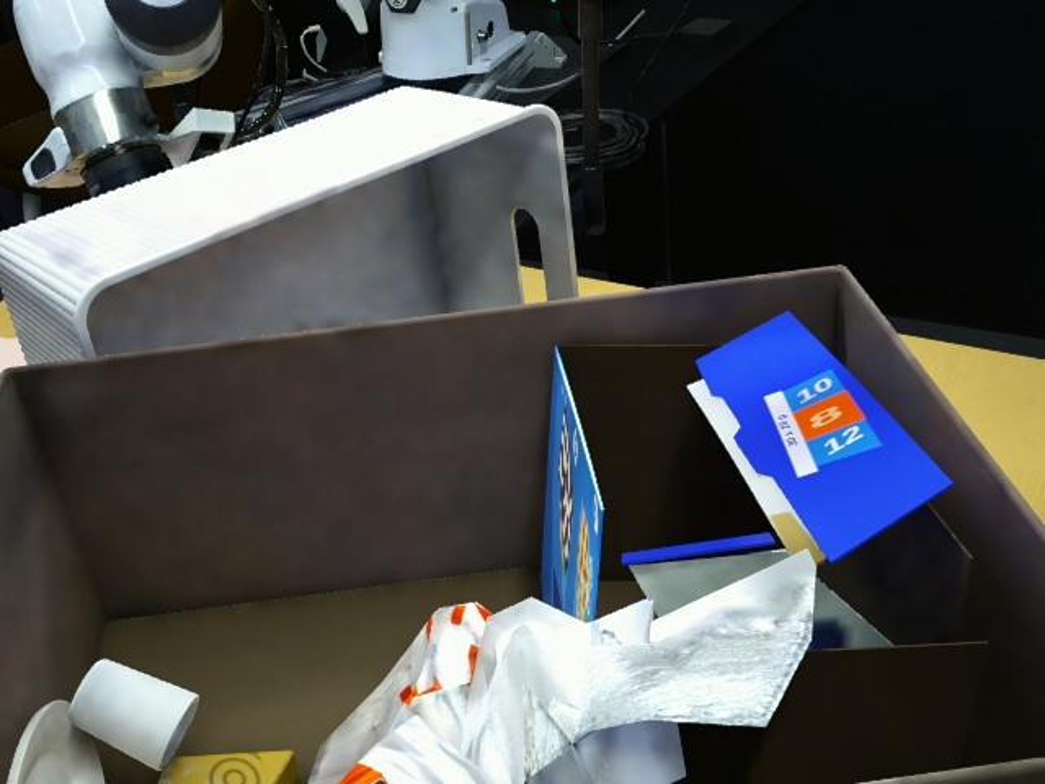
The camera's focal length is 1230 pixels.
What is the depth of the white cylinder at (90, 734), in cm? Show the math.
Actual size ≈ 7.0 cm
Edges: (36, 713), (167, 764)
Size in pixels = √((167 − 36)² + (764 − 713)²) = 141 px
Distance from the camera = focal length × actual size / size in pixels = 1230 × 7.0 / 141 = 61.1 cm
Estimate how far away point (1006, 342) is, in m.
2.513
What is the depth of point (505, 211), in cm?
97.9
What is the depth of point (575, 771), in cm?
42.2
